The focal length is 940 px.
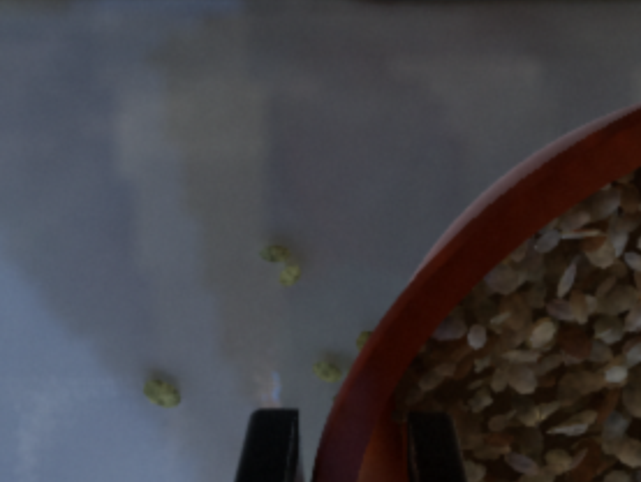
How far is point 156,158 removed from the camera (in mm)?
178

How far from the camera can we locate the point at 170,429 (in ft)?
0.684

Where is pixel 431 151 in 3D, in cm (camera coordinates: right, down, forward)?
(2.2, -1.7, 18.3)

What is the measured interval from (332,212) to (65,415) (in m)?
0.074

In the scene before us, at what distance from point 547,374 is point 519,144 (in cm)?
5.6

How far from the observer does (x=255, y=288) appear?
193 mm

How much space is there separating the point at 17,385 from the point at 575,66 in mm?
130

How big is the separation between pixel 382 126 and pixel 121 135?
4.9 centimetres

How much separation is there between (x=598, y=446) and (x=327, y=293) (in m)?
0.066

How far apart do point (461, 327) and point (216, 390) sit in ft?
0.279

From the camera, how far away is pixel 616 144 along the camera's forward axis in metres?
0.102

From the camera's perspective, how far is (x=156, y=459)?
0.697 ft

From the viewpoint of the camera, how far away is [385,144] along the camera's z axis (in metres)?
0.181

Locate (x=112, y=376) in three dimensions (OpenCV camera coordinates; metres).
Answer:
(-0.044, 0.029, 0.200)

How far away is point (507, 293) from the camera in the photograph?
13.5cm

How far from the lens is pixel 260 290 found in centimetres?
19.3

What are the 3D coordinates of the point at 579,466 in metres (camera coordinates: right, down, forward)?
(0.042, 0.037, 0.152)

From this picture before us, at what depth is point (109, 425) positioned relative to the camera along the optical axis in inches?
8.11
